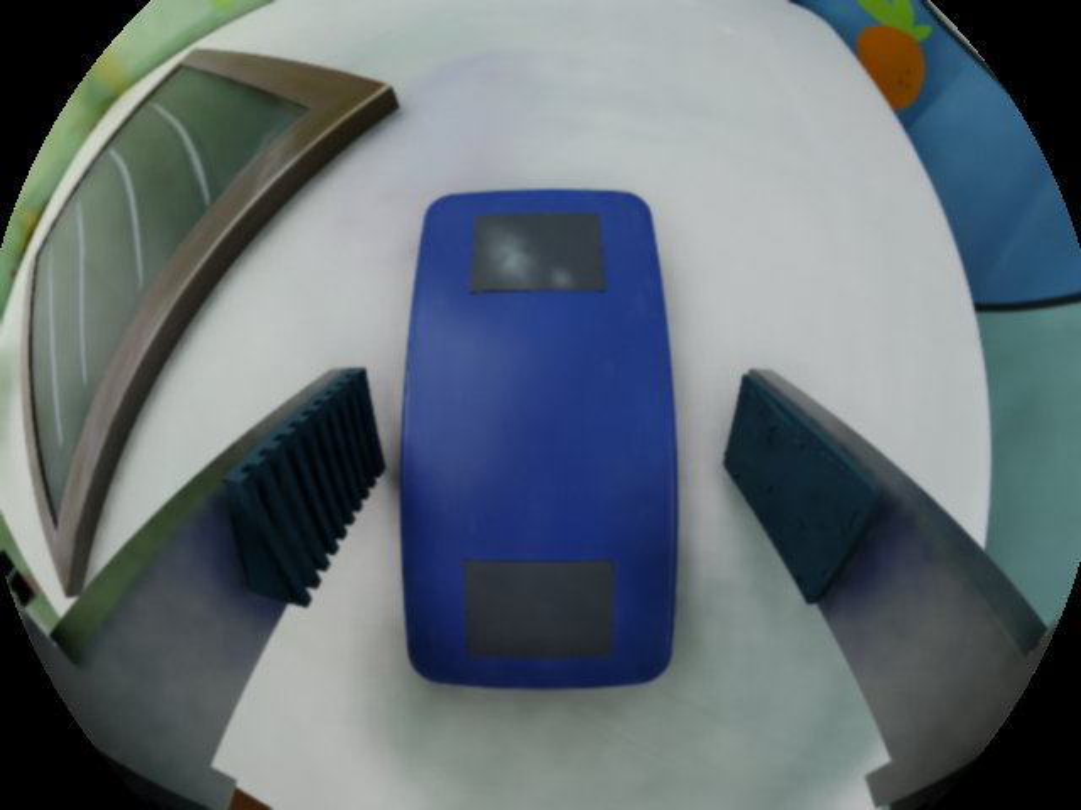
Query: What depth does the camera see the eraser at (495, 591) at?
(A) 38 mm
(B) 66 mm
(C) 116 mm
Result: (B)
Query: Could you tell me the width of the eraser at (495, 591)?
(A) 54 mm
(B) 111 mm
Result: (A)
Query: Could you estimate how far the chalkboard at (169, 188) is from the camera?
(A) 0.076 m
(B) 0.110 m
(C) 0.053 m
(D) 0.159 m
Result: (B)
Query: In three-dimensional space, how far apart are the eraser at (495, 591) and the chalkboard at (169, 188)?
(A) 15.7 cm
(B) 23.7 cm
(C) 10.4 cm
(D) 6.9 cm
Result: (B)
